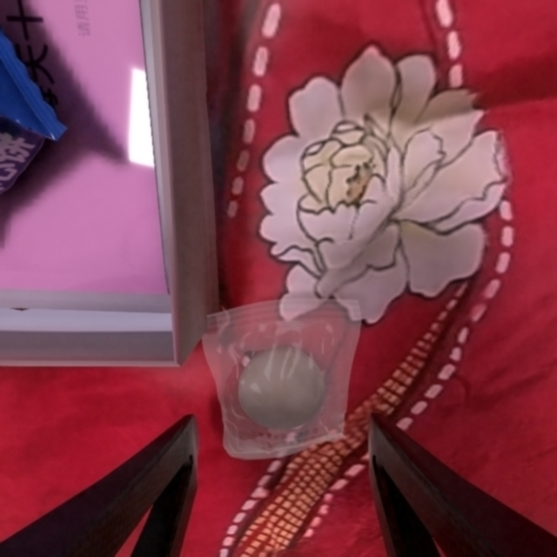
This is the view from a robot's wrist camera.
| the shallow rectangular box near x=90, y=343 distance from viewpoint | 8 cm |
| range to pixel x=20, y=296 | 10 cm |
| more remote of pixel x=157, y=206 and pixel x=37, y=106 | pixel x=157, y=206 |
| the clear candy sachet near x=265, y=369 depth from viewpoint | 9 cm |
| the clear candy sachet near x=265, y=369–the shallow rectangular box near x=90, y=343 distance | 6 cm |
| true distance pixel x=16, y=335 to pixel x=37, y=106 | 7 cm |
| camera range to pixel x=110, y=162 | 9 cm |
